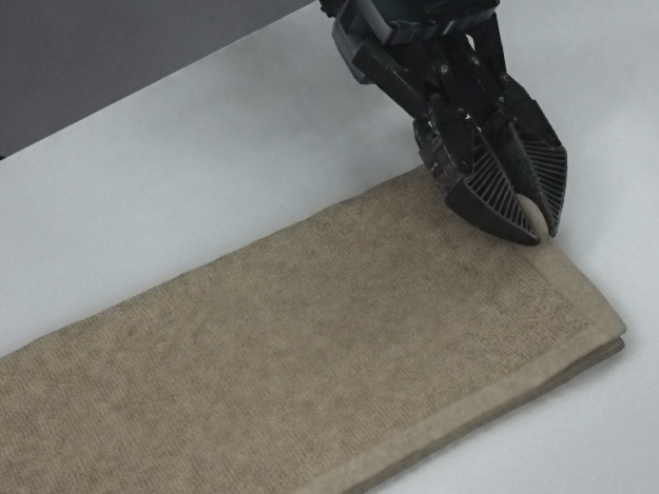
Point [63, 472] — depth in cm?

48.0 cm.

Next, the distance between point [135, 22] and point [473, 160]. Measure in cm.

167.6 cm.

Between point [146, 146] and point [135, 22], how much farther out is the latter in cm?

143.9 cm.

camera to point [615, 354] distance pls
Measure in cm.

50.8 cm.

